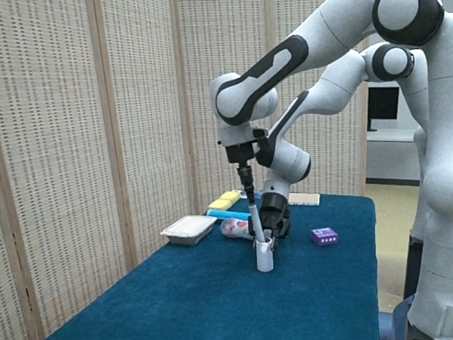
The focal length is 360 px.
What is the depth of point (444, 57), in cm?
63.1
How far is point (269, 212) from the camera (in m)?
1.10
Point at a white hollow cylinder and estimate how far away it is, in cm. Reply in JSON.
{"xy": [265, 260], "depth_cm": 104.2}
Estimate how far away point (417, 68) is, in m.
1.03
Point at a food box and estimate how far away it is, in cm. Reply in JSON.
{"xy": [183, 241], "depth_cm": 122.5}
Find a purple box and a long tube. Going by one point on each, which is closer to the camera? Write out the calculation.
Purple box: pixel (321, 234), depth ≈ 123.1 cm
Long tube: pixel (253, 214), depth ≈ 101.7 cm
Depths: 101.7 < 123.1
Answer: long tube
